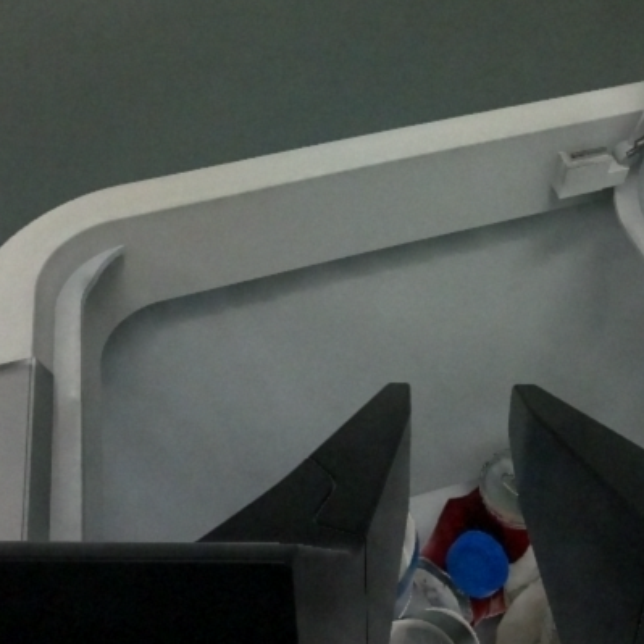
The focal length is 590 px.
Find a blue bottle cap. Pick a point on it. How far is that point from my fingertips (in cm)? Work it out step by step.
Where the fingertips would meet: at (459, 410), depth ≈ 10.8 cm
Blue bottle cap: at (489, 565), depth ≈ 39.0 cm
Ahead = object depth - fingertip depth = 39.0 - 10.8 = 28.2 cm
Right of the fingertips ≈ 4.5 cm
Down from the fingertips ≈ 13.7 cm
Straight-line distance = √(ahead² + right² + down²) = √(28.2² + 4.5² + 13.7²) = 31.7 cm
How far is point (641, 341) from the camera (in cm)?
28.6
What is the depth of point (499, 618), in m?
0.413
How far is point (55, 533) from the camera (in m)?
0.124
